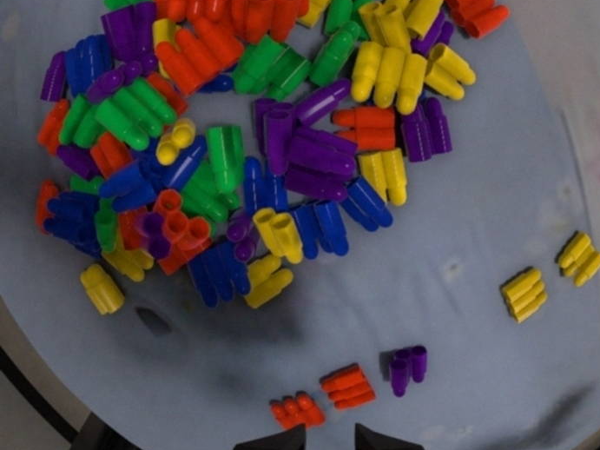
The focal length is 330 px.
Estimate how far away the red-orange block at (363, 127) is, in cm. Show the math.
Real size ≈ 2.8 cm
Opposite edges: (363, 106), (364, 150)
Size in pixels = √((364 - 363)² + (150 - 106)²) = 44 px
Distance = focal length × real size / size in pixels = 330 × 2.8 / 44 = 21.0 cm
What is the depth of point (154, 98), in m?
0.171
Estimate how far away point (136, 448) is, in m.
0.370
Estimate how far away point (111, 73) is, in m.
0.139
